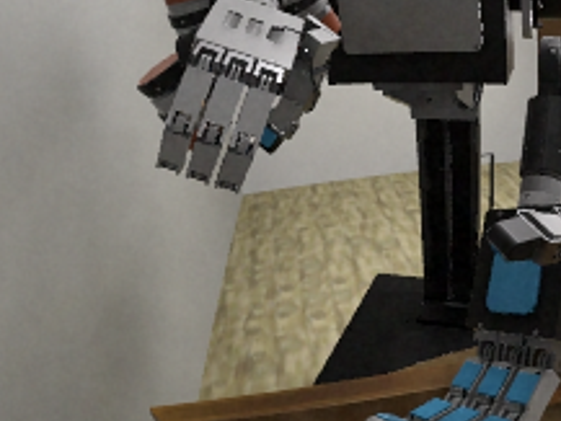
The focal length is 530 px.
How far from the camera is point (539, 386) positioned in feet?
1.154

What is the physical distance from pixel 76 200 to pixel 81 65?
29.1cm

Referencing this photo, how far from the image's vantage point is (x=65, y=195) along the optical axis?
958 mm

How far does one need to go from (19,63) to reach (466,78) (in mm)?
728

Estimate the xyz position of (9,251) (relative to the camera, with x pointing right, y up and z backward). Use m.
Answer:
(-0.420, -0.049, -0.739)

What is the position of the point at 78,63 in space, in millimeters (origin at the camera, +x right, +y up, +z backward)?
(-427, 320, -1037)

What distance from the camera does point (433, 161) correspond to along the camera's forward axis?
1173 mm

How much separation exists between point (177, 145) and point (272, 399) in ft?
0.893

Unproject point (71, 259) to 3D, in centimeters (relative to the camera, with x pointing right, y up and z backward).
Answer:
(-40.4, -8.2, -95.6)

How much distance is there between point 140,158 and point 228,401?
103.5 cm

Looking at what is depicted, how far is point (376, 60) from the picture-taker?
841 millimetres

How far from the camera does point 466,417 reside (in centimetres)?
36.5

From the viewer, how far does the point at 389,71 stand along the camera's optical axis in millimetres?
839

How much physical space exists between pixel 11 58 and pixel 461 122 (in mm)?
898

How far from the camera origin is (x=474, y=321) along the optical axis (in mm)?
436

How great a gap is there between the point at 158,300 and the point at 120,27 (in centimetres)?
77.4

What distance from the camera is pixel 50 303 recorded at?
85.2 centimetres

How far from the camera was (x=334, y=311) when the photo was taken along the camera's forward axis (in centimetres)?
204.3
